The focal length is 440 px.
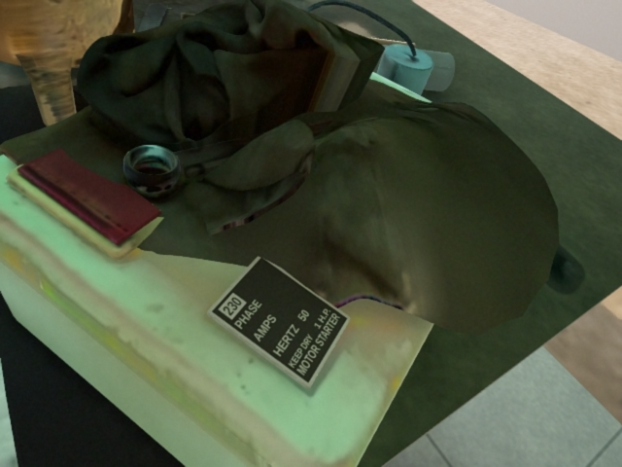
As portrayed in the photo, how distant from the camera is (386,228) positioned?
193 millimetres

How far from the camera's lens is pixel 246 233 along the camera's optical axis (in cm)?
20.0

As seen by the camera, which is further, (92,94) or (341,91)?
(341,91)

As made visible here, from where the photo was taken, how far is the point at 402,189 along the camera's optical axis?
20.3 cm

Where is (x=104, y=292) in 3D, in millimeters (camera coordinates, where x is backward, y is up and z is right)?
(-171, -23, -81)

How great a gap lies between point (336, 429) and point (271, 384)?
2.8 cm

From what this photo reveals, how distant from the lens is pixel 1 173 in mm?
199

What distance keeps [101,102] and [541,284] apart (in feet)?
0.789

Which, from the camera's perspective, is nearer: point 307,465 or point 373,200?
point 307,465

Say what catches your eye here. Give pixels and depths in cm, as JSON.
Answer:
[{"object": "dark rag", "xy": [425, 227], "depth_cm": 20.1}]

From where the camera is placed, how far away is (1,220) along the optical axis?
0.184 meters

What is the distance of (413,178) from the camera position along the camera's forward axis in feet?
0.687

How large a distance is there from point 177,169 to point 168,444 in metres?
0.137

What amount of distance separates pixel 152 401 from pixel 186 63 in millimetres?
168

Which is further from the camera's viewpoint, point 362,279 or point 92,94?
point 92,94

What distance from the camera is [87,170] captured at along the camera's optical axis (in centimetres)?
20.4

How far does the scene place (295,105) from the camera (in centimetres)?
26.4

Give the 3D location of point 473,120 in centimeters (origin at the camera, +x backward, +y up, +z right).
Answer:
(-31.4, 8.1, 11.7)
